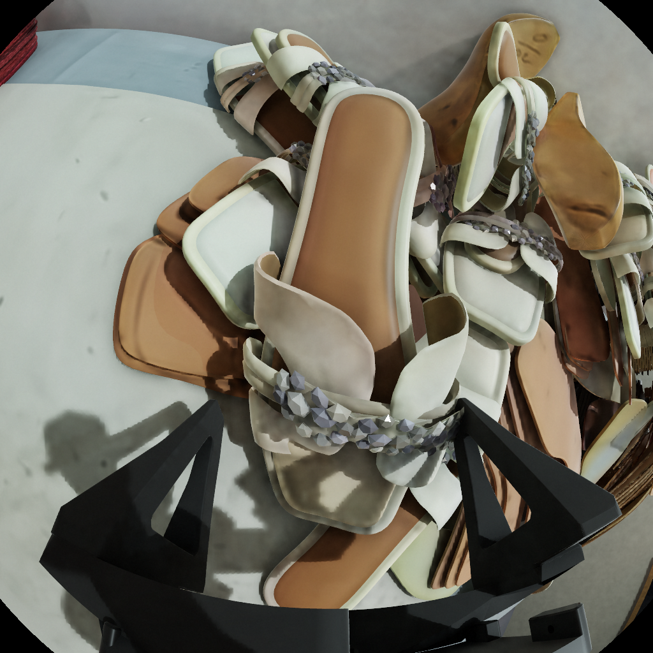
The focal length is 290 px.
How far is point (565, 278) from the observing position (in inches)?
8.01

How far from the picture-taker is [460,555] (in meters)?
0.176

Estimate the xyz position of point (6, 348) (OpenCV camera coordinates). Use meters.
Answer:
(-0.188, 0.013, 0.097)

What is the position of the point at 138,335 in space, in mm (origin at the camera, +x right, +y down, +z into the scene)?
(-98, 5, 132)

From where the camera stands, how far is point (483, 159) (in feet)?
0.412

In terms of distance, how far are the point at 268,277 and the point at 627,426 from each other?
395 mm

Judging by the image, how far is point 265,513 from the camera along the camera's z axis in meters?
0.150

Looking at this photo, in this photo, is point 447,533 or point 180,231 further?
point 447,533

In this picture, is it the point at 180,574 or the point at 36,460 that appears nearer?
the point at 180,574

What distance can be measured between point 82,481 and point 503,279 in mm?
285

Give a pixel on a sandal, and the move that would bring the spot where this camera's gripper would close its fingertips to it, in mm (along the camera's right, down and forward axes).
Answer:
[337, 289], offset (-1, -51, 14)

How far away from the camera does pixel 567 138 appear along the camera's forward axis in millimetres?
142

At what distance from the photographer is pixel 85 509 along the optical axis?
0.142ft

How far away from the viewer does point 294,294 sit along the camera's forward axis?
0.328 feet

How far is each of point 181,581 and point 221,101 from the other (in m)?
0.294

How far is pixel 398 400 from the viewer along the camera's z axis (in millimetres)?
95

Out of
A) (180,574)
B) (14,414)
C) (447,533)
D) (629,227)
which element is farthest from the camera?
(447,533)

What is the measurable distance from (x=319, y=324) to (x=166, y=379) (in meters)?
0.100
